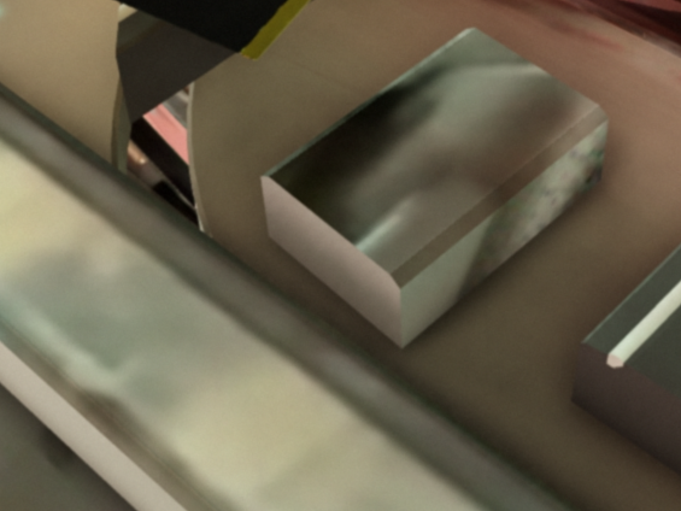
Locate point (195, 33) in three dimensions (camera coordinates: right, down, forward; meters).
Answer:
(-0.019, -0.030, 0.173)

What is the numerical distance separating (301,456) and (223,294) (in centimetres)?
3.1

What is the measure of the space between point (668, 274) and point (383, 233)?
0.142 feet

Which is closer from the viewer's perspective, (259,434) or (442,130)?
(259,434)

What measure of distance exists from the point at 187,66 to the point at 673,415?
3.75 inches

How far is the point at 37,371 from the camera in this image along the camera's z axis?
0.191 metres

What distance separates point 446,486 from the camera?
0.174 meters

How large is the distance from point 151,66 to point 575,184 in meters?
0.075

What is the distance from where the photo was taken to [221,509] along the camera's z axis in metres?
0.173

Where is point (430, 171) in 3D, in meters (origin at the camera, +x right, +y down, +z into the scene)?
(0.015, -0.014, 0.213)

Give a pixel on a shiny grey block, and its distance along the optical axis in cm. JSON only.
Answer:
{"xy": [340, 211], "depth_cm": 20.8}

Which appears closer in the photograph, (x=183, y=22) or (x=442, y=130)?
(x=183, y=22)

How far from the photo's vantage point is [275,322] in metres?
0.193

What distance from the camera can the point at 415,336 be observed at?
8.30 inches

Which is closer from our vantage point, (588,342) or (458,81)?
(588,342)

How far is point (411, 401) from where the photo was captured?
18.3 centimetres

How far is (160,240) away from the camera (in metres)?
0.205

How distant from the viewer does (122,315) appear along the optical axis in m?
0.195
